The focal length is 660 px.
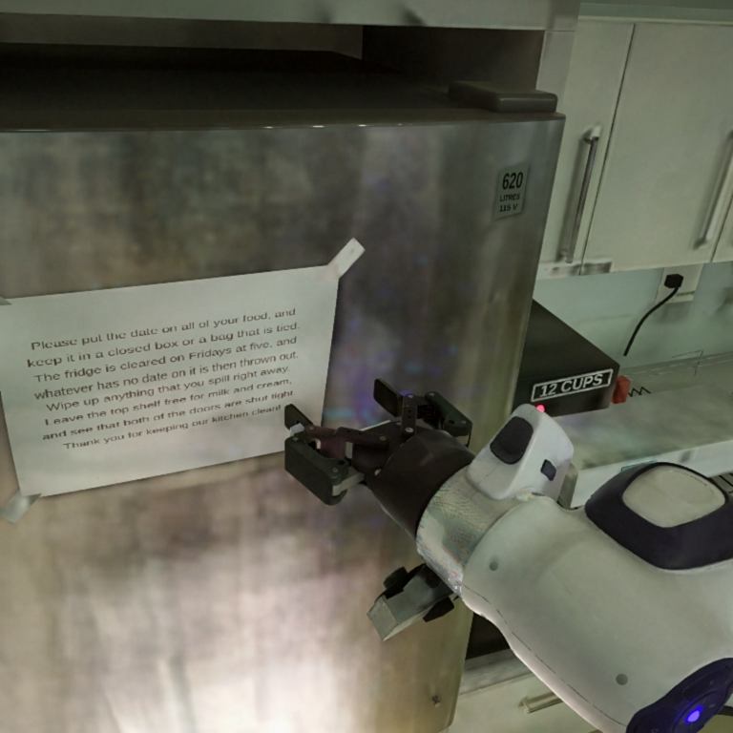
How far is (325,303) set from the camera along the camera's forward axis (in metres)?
0.600

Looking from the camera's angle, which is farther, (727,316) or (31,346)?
(727,316)

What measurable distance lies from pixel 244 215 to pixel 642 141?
97.0 centimetres

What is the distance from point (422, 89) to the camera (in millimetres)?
784

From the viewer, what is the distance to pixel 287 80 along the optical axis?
79.4 centimetres

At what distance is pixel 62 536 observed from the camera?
62.4 cm

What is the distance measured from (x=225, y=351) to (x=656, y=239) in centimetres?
108.1

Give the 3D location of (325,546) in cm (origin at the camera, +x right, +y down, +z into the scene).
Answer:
(-4.6, 20.6, 75.4)

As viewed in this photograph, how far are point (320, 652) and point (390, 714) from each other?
0.229 metres

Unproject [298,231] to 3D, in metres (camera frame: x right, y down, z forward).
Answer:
(-0.058, -0.115, 0.559)

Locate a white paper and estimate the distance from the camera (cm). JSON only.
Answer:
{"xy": [209, 374], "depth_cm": 58.6}

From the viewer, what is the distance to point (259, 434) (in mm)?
641

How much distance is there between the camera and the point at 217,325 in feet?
1.865

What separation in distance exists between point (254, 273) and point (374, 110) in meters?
0.190

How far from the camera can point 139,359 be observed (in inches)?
21.87

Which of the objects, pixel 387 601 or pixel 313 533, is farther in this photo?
pixel 313 533

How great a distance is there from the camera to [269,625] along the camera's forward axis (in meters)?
0.782

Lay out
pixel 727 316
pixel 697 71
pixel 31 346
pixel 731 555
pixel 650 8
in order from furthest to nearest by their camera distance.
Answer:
pixel 727 316 → pixel 650 8 → pixel 697 71 → pixel 31 346 → pixel 731 555
